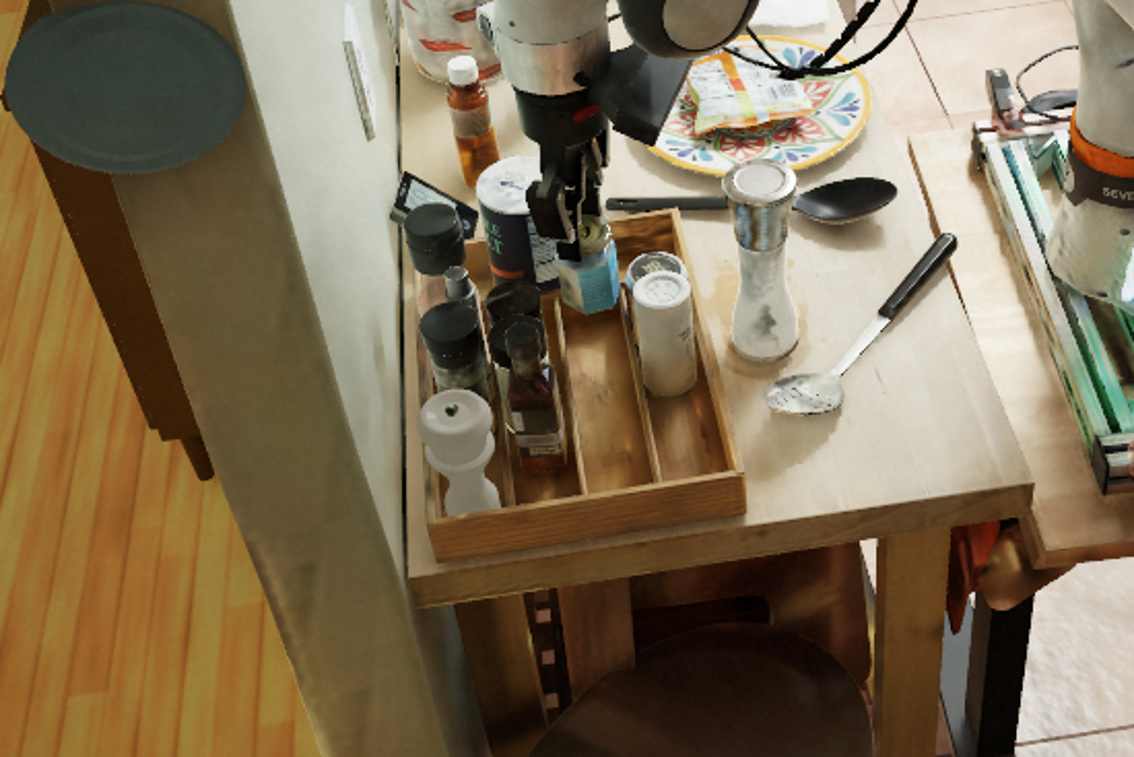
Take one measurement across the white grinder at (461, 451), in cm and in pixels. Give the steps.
Physical size ≈ 5.6 cm
Opposite edges: (425, 455), (494, 448)
Size in the image = √((494 − 425)² + (455 − 448)²) = 69 px
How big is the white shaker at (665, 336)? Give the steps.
Physical size ≈ 11.9 cm
Opposite edges: (660, 272), (671, 398)
Size in the image = √((671 − 660)² + (398 − 272)²) = 126 px
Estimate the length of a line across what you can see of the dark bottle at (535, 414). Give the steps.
Physical size ≈ 4.4 cm
Opposite edges: (511, 419), (562, 410)
Size in the image = √((562 − 511)² + (419 − 410)²) = 52 px
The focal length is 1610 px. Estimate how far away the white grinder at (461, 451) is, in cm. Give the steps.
Depth = focal length × physical size ÷ size in the image = 1610 × 5.6 ÷ 69 = 130.7 cm
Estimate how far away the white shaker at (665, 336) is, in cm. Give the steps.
Depth = focal length × physical size ÷ size in the image = 1610 × 11.9 ÷ 126 = 152.1 cm
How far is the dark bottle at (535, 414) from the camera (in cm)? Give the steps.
Depth = focal length × physical size ÷ size in the image = 1610 × 4.4 ÷ 52 = 136.2 cm
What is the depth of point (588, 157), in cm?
135.7
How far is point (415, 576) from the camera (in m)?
1.342
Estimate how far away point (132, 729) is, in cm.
235.2
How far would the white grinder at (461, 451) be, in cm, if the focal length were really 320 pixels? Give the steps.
Depth = focal length × physical size ÷ size in the image = 320 × 5.6 ÷ 69 = 26.0 cm
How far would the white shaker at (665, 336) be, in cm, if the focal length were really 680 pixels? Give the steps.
Depth = focal length × physical size ÷ size in the image = 680 × 11.9 ÷ 126 = 64.2 cm
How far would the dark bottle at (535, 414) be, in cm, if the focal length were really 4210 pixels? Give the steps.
Depth = focal length × physical size ÷ size in the image = 4210 × 4.4 ÷ 52 = 356.2 cm
